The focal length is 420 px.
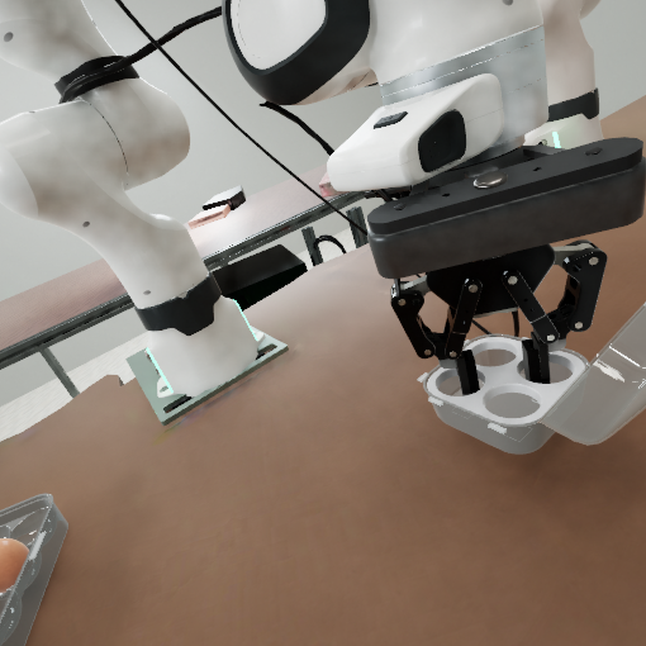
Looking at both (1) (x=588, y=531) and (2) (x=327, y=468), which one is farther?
(2) (x=327, y=468)

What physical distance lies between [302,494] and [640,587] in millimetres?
239

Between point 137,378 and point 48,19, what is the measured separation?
0.483 meters

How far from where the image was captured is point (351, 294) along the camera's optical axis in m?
0.742

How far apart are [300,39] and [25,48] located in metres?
0.368

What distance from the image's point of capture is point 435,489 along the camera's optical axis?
34.0 cm

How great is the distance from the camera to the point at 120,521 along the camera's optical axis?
1.357 feet

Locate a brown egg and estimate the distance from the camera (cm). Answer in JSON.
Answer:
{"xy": [3, 557], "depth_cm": 34.4}

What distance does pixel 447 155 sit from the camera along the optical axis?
8.41 inches

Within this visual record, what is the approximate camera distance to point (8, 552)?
0.348 m

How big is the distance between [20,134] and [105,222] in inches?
4.35

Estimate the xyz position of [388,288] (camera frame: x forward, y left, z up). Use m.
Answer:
(0.717, -0.109, 0.058)

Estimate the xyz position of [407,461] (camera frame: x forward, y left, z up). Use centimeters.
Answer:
(37.4, -7.4, -12.4)

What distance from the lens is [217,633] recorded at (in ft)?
0.942

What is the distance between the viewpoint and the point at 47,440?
612 millimetres

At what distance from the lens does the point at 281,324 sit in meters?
0.719

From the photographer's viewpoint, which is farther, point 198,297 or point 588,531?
point 198,297

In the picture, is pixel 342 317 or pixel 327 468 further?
pixel 342 317
